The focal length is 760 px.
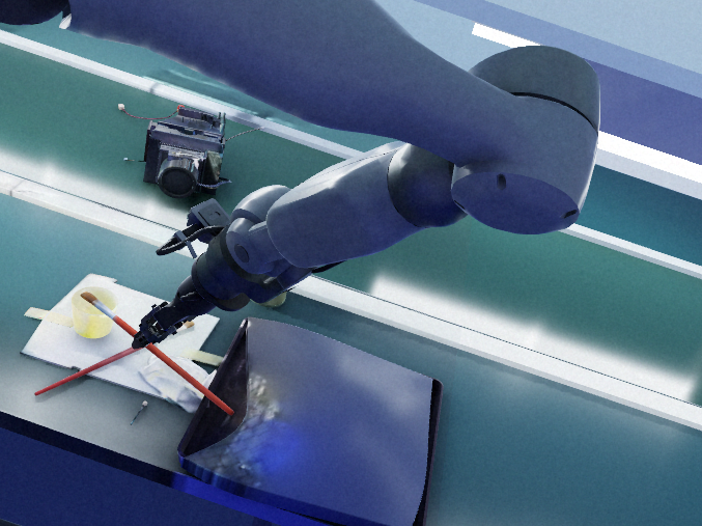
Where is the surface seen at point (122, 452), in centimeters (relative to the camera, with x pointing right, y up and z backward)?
(-27.8, -23.1, -92.1)

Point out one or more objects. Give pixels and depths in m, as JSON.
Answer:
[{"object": "dark rectangular slab", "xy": [317, 416], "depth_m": 0.989}, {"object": "thin brush", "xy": [108, 361], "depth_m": 1.020}, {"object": "black projector housing", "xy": [177, 173], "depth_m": 1.313}, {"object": "red handled brush", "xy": [171, 364], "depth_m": 1.002}]

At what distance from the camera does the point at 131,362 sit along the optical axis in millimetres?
1038

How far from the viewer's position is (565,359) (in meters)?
1.314

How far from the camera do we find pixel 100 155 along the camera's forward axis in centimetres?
144.7

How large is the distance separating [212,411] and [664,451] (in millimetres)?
710

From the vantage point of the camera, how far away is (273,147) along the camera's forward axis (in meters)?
1.655

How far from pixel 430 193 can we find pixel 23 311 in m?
0.734

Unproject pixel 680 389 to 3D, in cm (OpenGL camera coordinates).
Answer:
(58.6, -22.5, -133.3)

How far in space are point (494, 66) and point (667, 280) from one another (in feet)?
4.228

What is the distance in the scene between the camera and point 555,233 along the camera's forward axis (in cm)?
168.1

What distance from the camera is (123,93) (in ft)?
5.485

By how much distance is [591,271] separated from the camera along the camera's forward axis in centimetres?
158.9

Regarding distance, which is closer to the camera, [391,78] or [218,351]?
[391,78]

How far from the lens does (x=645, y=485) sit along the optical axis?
1114 mm

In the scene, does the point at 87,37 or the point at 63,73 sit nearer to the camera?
the point at 63,73

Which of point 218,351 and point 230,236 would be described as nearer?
point 230,236

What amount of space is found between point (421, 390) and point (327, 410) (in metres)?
0.178
